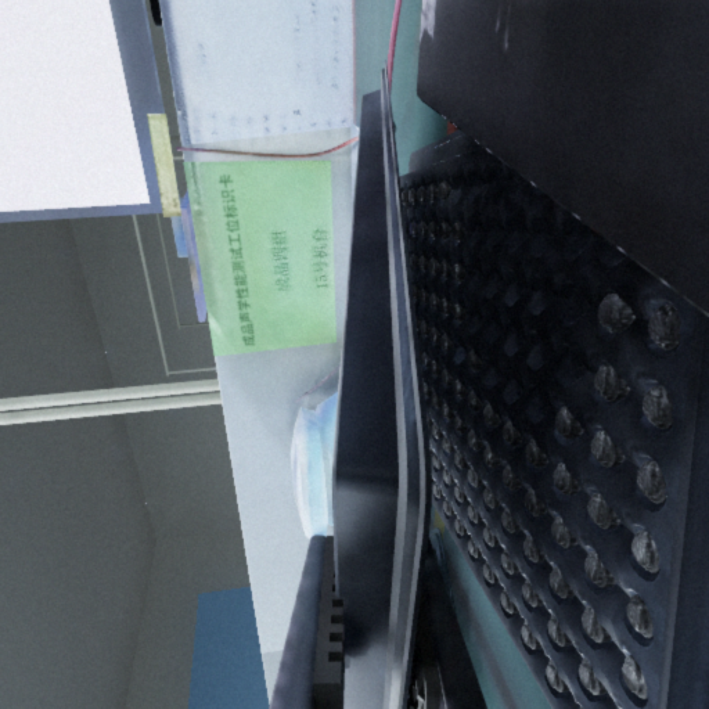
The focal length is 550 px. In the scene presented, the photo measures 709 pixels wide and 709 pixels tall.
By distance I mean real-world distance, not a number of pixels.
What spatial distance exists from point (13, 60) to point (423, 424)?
1.860 ft

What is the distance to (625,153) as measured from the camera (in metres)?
0.100

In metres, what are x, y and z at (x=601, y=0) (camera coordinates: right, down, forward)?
(0.046, -0.066, 0.103)

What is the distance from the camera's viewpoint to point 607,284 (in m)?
0.137

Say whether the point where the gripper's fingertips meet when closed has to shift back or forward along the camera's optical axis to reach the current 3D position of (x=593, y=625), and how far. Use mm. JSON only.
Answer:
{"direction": "forward", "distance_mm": 37}

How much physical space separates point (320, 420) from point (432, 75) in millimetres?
496

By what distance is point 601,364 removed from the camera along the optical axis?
0.146 meters

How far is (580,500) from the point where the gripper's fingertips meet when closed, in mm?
76

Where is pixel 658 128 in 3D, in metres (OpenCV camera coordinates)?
(0.050, -0.038, 0.092)

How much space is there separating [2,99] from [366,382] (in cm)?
54.9

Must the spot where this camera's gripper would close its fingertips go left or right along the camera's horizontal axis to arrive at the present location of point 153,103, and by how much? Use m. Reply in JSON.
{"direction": "left", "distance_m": 0.188}

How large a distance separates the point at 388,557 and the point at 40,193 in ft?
1.859

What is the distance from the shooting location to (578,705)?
177mm

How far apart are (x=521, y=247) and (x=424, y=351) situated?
0.470ft

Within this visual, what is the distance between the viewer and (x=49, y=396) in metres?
1.195

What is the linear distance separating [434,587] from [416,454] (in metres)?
0.046

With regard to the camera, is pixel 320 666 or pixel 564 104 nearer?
pixel 320 666

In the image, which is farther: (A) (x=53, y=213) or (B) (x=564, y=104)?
(A) (x=53, y=213)

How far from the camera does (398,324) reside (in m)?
0.091

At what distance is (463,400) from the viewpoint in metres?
0.257

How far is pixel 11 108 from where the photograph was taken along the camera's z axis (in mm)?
488

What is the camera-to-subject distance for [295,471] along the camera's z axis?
2.108 feet

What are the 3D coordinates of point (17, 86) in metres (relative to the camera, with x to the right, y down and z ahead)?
(-0.294, -0.234, 0.481)

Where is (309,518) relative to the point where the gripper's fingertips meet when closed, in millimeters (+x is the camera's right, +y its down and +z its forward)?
(-54, 136, 504)

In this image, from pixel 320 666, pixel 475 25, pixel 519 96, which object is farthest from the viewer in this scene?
pixel 475 25

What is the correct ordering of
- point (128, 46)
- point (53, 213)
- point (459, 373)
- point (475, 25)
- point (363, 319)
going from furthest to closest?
point (53, 213)
point (128, 46)
point (459, 373)
point (475, 25)
point (363, 319)

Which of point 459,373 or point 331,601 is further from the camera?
point 459,373
